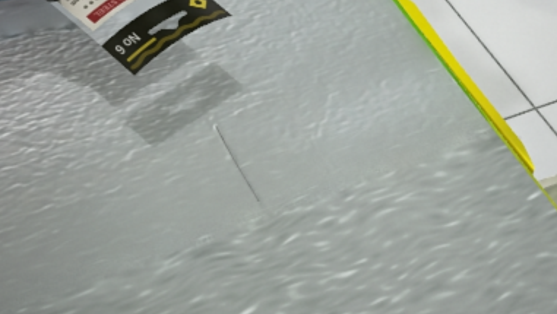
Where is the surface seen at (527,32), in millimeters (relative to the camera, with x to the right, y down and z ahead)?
(405, -203, 1803)

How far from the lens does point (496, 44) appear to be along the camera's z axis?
5.842 feet

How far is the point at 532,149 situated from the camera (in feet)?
5.399

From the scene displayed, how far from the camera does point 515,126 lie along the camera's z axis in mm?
1672

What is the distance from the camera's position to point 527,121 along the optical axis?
1680 millimetres

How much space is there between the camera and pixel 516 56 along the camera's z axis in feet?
5.798

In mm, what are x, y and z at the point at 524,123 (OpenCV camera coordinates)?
(371, -51, 1677)

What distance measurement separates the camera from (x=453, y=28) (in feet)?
5.894

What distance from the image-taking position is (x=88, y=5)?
0.604 meters

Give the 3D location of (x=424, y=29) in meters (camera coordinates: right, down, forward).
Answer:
(0.097, -0.084, 0.736)

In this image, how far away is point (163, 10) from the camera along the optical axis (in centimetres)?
60.2

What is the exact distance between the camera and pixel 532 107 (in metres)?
1.700
